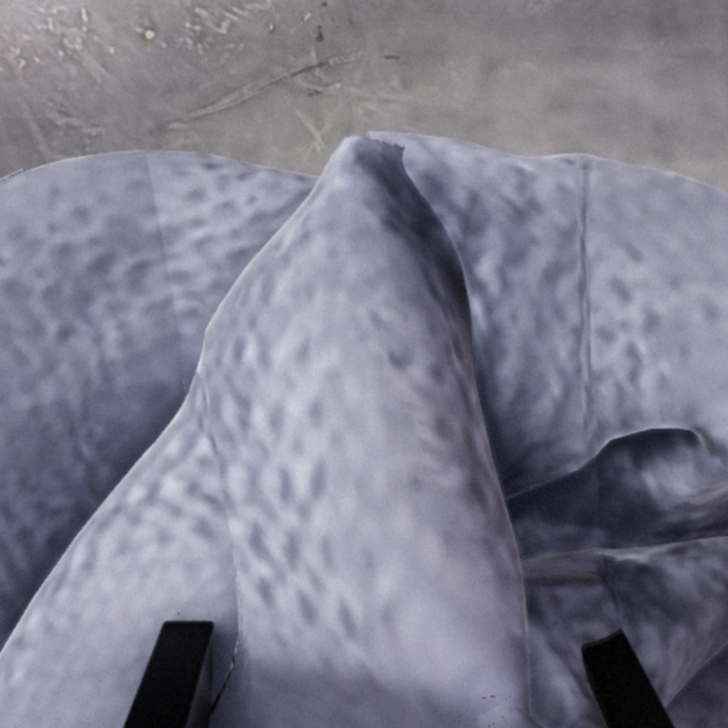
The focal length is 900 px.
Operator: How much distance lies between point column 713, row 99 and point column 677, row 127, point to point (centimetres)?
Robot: 1.5 centimetres
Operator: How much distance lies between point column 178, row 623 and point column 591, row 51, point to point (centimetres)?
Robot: 27.0 centimetres
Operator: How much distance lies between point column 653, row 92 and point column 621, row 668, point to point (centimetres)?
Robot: 26.5 centimetres
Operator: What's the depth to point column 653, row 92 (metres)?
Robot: 0.327 metres
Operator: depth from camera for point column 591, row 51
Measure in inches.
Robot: 12.6 inches
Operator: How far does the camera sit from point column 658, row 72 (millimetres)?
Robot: 323 millimetres
